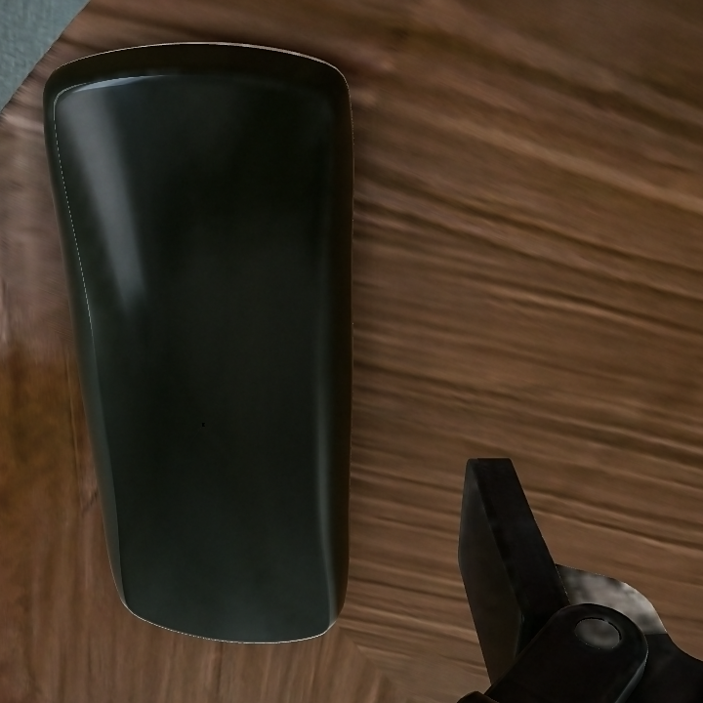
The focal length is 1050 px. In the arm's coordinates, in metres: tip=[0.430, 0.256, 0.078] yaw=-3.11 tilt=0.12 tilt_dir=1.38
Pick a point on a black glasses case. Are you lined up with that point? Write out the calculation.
Black glasses case: at (180, 145)
Where the gripper would land: (214, 343)
Gap right in the image ~ -0.006 m
Gap up in the image ~ 0.041 m
Image right, in the arm's axes = (cos(yaw), sin(yaw)) = (cos(-3.11), sin(-3.11)) = (-1.000, -0.032)
Image up, in the arm's axes = (-sin(yaw), cos(yaw)) = (0.032, -1.000)
Move = gap right * image right + gap up * image up = -0.006 * (-1.000, -0.032) + 0.041 * (0.032, -1.000) = (0.007, -0.041) m
Goal = tip + move = (0.430, 0.256) + (0.007, -0.041) = (0.437, 0.215) m
Distance to move = sqrt(0.007**2 + (-0.041)**2) = 0.042 m
Lined up (within 0.02 m)? 0.042 >= 0.02, so no
